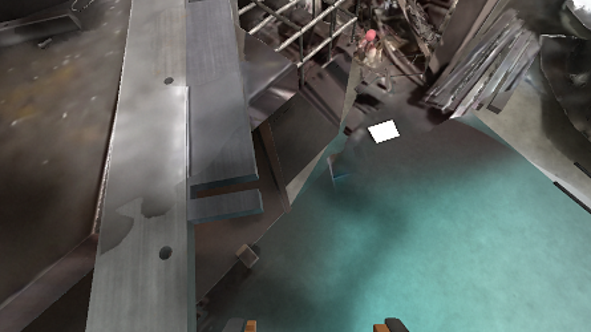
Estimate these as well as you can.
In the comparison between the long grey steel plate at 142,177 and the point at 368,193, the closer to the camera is the long grey steel plate at 142,177.
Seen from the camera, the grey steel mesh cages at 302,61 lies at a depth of 549 mm.
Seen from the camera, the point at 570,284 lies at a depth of 844 mm.
